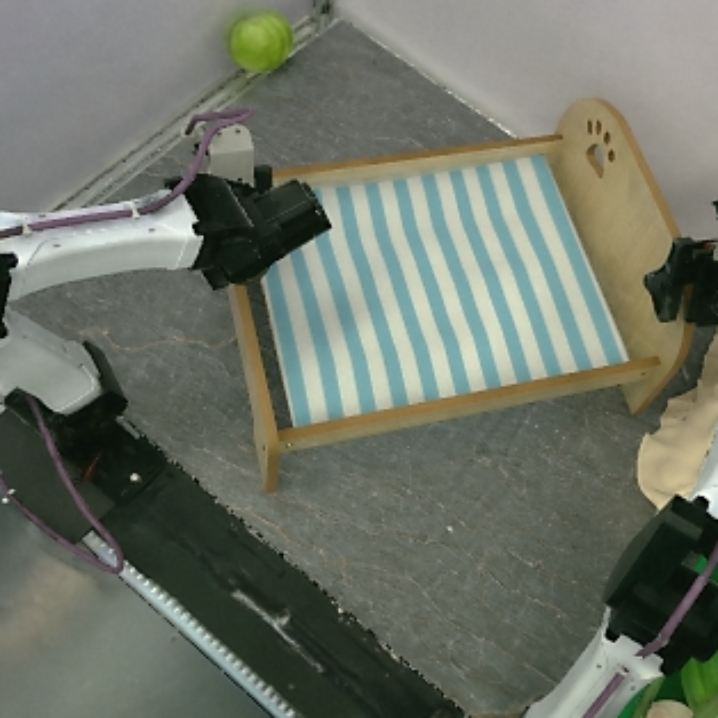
Would a 0.04 m slot accommodate the green cabbage ball widthwise? Yes or no?

no

What distance is the green cabbage ball from the camera at? I need it in m.

about 1.44 m

